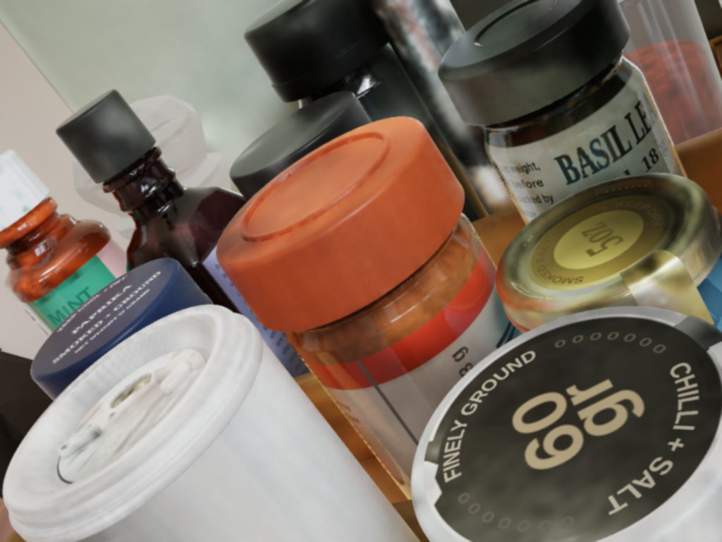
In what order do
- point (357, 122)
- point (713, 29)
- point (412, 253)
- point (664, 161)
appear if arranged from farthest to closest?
point (713, 29) → point (357, 122) → point (664, 161) → point (412, 253)

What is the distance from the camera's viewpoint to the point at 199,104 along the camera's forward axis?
37.4 cm

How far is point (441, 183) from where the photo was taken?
0.17 metres

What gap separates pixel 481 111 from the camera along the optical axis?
7.92 inches

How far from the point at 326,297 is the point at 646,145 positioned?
96 millimetres

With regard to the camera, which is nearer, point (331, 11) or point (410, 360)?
point (410, 360)

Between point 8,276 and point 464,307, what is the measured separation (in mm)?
188

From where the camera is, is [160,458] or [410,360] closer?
[160,458]

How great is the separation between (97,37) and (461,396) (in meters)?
0.30

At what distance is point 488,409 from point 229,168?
0.28 meters

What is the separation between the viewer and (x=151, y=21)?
0.35m

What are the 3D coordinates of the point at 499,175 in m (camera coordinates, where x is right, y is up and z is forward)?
(0.038, 0.026, 0.222)

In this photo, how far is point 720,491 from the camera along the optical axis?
9.8 centimetres

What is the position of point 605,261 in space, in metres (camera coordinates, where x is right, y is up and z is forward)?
(0.049, 0.002, 0.160)

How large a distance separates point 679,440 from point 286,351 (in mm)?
192

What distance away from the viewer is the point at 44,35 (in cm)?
37.3

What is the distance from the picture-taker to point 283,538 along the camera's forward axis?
0.13m

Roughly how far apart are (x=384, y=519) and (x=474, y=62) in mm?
111

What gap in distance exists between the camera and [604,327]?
0.434ft

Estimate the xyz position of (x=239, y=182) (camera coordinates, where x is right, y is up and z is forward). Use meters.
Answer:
(-0.036, 0.026, 0.234)

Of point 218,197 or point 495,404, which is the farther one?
point 218,197

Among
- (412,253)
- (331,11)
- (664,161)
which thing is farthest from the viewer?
(331,11)

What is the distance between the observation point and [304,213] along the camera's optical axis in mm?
171
